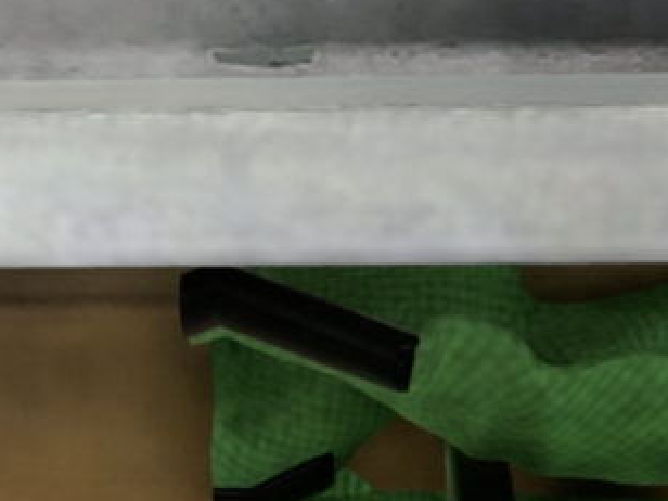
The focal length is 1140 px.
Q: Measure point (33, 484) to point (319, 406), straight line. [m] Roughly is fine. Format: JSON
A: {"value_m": 0.05}
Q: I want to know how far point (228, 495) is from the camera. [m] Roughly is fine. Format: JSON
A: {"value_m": 0.17}
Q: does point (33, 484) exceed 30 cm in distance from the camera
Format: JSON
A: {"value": false}
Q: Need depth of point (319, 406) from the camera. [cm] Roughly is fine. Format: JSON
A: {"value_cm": 17}
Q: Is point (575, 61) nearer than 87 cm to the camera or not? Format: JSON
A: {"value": true}
